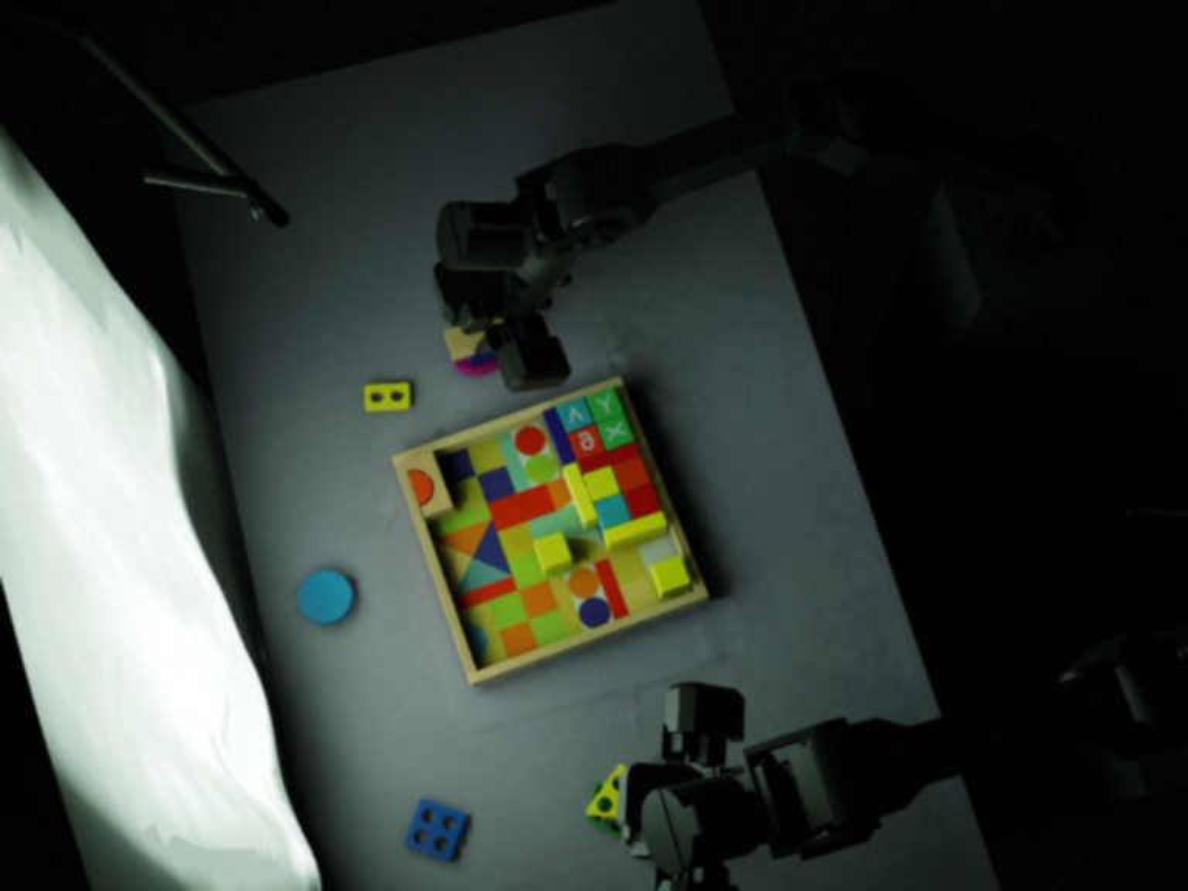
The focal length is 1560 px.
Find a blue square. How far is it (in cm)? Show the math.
Position in the image: (436, 832)
Opposite edges: (427, 853), (444, 805)
Size in pixels = √((444 - 427)² + (853 - 805)²) = 51 px
Real size ≈ 4.4 cm
Distance from the camera = focal length · real size / size in pixels = 1560 · 4.4 / 51 = 134.6 cm
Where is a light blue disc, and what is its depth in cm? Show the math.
Position in the image: (333, 594)
Opposite edges: (298, 598), (354, 598)
Size in pixels = 354 - 298 = 56 px
Real size ≈ 5.2 cm
Distance from the camera = focal length · real size / size in pixels = 1560 · 5.2 / 56 = 144.9 cm
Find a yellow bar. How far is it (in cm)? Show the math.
Position in the image: (625, 537)
Opposite edges: (605, 541), (666, 520)
Size in pixels = √((666 - 605)² + (541 - 520)²) = 65 px
Real size ≈ 6.1 cm
Distance from the camera = focal length · real size / size in pixels = 1560 · 6.1 / 65 = 146.4 cm
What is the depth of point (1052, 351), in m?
1.79
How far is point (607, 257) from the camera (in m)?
1.60
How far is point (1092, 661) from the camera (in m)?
1.10
